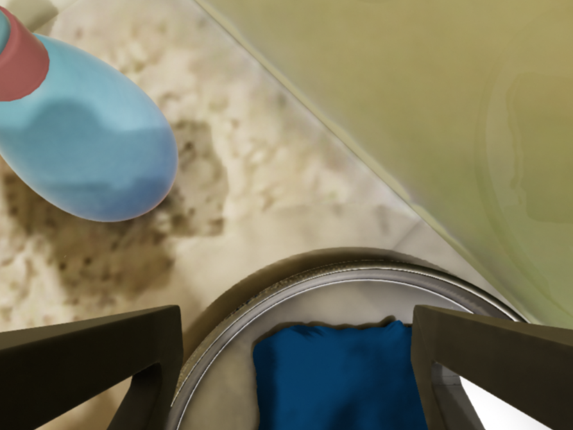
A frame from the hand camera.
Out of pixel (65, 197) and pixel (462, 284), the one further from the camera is pixel (462, 284).
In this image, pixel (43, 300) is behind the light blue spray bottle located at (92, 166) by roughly 7.6 cm.
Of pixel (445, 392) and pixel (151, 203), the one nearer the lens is pixel (445, 392).
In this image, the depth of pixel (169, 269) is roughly 28.1 cm.
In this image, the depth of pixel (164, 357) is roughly 8.6 cm.
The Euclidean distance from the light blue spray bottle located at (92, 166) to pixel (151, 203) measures 6.1 cm.
